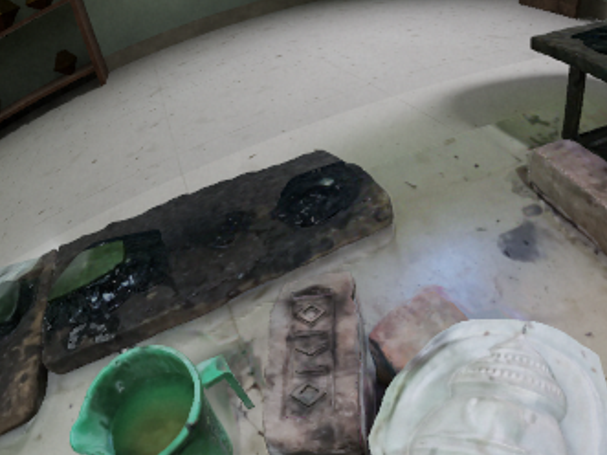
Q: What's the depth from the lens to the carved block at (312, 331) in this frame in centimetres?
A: The camera is 49.3 cm from the carved block at (312, 331).
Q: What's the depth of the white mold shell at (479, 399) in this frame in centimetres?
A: The camera is 32.8 cm from the white mold shell at (479, 399).
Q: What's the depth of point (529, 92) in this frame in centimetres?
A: The camera is 103.2 cm from point (529, 92).
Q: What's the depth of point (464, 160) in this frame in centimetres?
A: The camera is 82.8 cm from point (464, 160).
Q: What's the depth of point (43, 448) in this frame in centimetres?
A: The camera is 51.3 cm from point (43, 448).
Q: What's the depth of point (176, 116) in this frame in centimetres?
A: The camera is 139.7 cm from point (176, 116).
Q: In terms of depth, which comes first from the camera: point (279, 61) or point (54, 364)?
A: It looks like point (54, 364) is nearer.
